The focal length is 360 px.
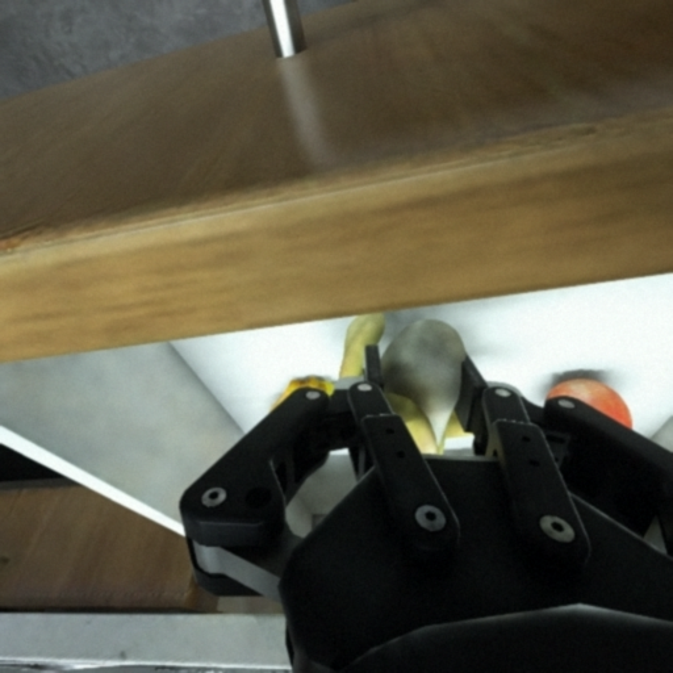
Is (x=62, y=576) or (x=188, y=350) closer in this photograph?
(x=188, y=350)

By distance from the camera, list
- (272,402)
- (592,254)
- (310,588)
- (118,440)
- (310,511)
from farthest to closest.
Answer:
(310,511), (272,402), (118,440), (310,588), (592,254)

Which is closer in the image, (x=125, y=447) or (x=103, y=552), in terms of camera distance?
(x=125, y=447)

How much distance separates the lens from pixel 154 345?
8.76 inches

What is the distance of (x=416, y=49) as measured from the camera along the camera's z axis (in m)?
0.062

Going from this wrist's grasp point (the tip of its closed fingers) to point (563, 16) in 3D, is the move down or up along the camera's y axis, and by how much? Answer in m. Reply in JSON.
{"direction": "up", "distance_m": 0.064}

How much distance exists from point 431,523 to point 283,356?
0.187 metres

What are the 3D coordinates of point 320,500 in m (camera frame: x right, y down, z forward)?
(-0.022, 0.215, 0.466)

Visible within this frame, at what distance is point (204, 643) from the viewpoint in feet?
0.833

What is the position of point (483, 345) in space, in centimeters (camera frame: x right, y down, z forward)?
(9.7, 0.6, 23.5)

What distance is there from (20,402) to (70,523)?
304 millimetres

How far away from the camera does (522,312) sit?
0.212 m

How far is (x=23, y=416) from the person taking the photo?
0.141 metres

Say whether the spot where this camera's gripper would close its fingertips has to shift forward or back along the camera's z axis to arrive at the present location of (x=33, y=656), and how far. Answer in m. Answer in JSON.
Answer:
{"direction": "forward", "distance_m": 0.098}

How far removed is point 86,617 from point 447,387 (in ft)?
1.124

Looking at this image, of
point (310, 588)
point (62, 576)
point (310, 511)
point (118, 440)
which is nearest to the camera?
point (310, 588)

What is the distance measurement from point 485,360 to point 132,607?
0.354m

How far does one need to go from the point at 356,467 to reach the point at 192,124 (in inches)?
4.14

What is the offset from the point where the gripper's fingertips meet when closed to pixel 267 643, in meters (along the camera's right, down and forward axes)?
(-0.084, 0.200, 0.076)

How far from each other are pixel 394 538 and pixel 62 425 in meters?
0.156

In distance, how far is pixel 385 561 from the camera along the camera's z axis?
0.070m

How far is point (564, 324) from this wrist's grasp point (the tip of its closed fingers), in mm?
117

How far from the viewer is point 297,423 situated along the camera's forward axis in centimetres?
10.7

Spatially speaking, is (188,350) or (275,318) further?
(188,350)

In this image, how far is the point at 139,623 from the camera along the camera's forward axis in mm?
270

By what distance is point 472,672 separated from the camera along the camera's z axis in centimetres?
3.6

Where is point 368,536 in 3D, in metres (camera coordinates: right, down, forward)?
(0.007, 0.042, 0.075)
